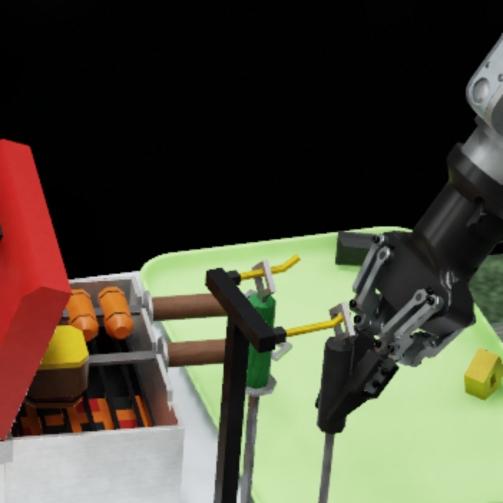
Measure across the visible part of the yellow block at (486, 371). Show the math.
Physical size ≈ 3.8 cm
Endpoints: (473, 395), (496, 354)
Size in pixels = sqrt((496 - 473)^2 + (395 - 354)^2) = 47 px
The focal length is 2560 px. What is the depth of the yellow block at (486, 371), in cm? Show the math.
Depth = focal length * physical size / size in pixels = 2560 * 3.8 / 47 = 207.0 cm
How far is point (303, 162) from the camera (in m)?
3.161
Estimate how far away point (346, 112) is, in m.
3.128
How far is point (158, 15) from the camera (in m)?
2.959
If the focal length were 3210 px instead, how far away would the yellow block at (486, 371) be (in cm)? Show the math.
Depth = focal length * physical size / size in pixels = 3210 * 3.8 / 47 = 259.5 cm
